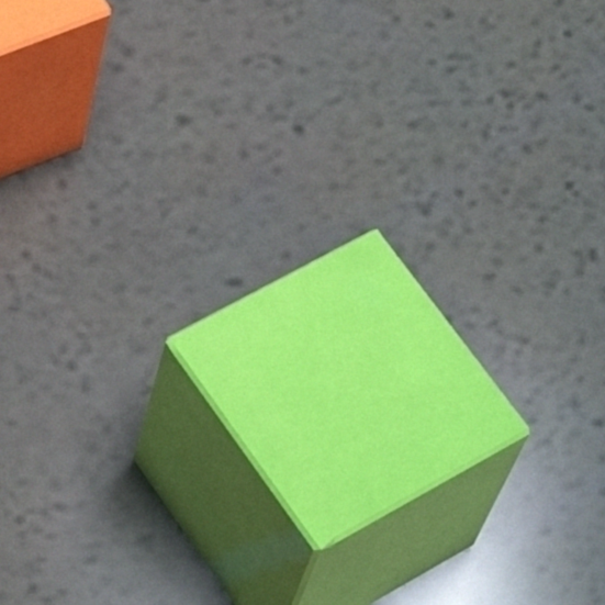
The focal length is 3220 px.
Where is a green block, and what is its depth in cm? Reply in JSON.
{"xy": [326, 433], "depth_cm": 66.2}
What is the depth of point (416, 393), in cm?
66.9
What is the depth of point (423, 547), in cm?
69.0
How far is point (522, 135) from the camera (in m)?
0.775
